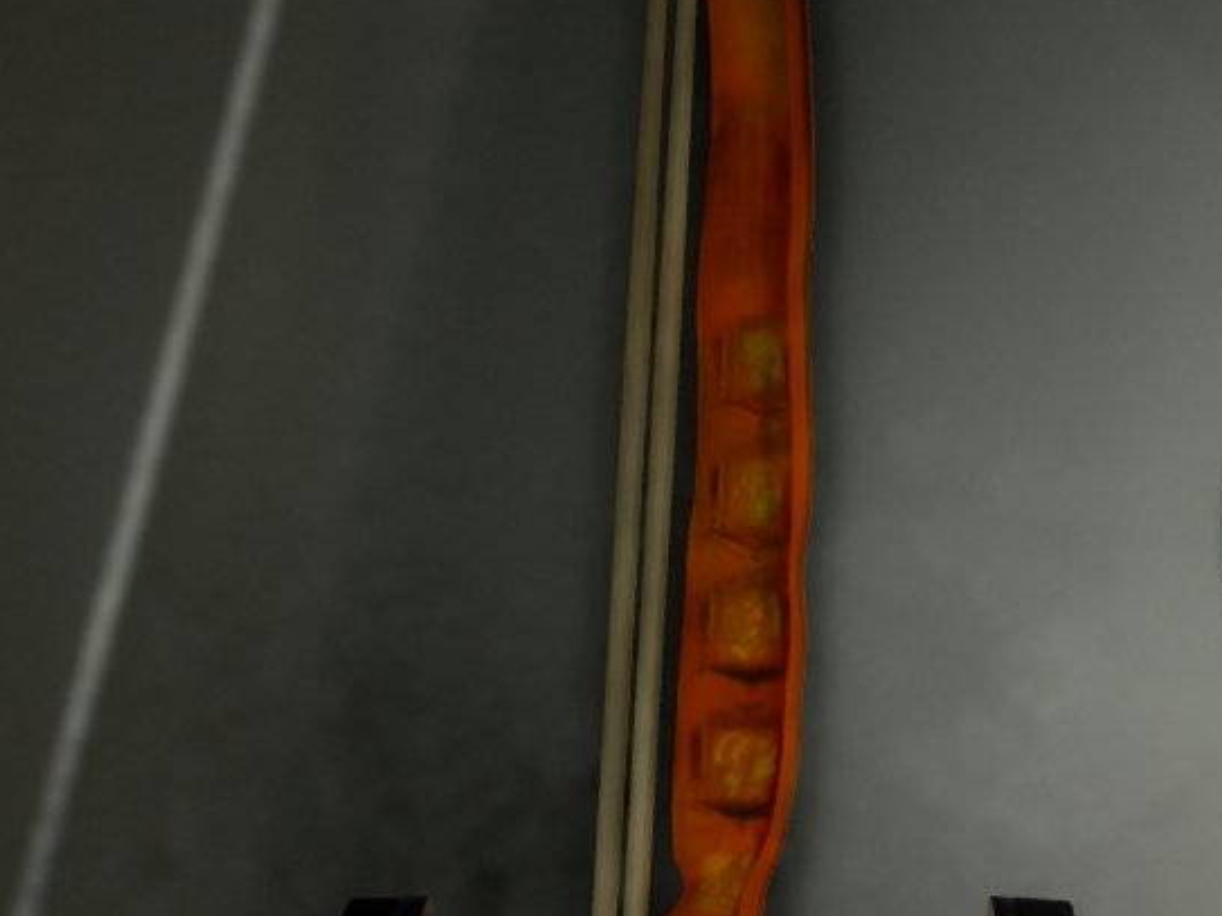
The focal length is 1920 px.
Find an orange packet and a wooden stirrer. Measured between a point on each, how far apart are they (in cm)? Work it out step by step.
Orange packet: at (757, 741), depth ≈ 38.4 cm
Wooden stirrer: at (685, 52), depth ≈ 40.5 cm
Gap in the image plane ≈ 14.3 cm
Depth gap = 40.5 − 38.4 = 2.1 cm
Straight-line distance = √(gap in the image plane² + depth gap²) = √(14.3² + 2.1²) = 14.5 cm
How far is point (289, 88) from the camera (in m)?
0.405
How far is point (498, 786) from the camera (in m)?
0.385
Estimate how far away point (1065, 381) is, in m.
0.403
